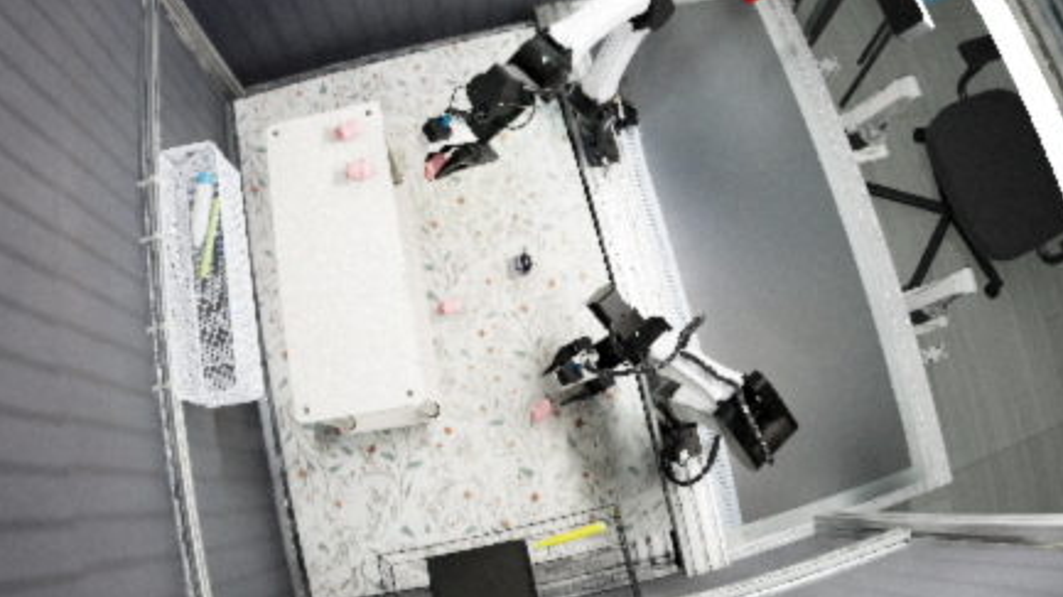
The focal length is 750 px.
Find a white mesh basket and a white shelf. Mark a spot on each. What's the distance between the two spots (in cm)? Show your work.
White mesh basket: at (227, 178), depth: about 112.9 cm
White shelf: at (376, 345), depth: about 110.3 cm
Offset in the image plane: about 35.0 cm
Depth offset = 112.9 - 110.3 = 2.6 cm
Distance = sqrt(offset in the image plane^2 + depth offset^2) = sqrt(35.0^2 + 2.6^2) = 35.1 cm
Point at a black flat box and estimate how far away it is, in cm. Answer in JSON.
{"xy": [482, 581], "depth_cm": 106.0}
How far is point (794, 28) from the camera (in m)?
1.592
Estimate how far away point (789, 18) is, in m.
1.600
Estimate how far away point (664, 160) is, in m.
1.518
